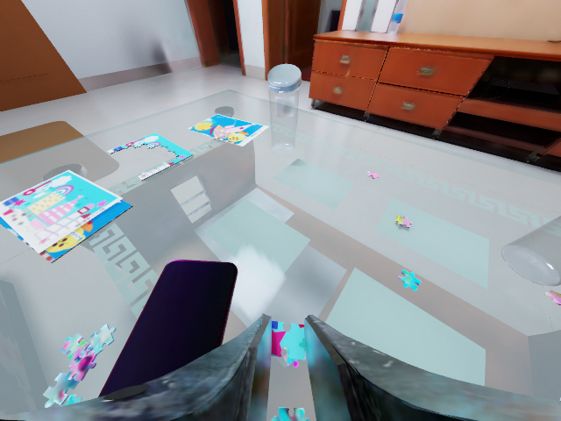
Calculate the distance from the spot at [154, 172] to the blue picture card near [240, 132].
The blue picture card near [240, 132] lies at a distance from the spot at [154, 172] of about 20.2cm.
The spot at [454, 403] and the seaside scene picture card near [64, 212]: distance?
The distance from the spot at [454, 403] to the seaside scene picture card near [64, 212] is 40.7cm.
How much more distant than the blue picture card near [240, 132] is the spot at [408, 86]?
The spot at [408, 86] sits deeper in the scene than the blue picture card near [240, 132], by 72.2cm.
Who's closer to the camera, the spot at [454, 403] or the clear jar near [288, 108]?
Measured from the camera, the closer of the spot at [454, 403] and the clear jar near [288, 108] is the spot at [454, 403].
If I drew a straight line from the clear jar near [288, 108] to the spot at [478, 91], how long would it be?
The straight-line distance between the clear jar near [288, 108] and the spot at [478, 91] is 160.5cm.
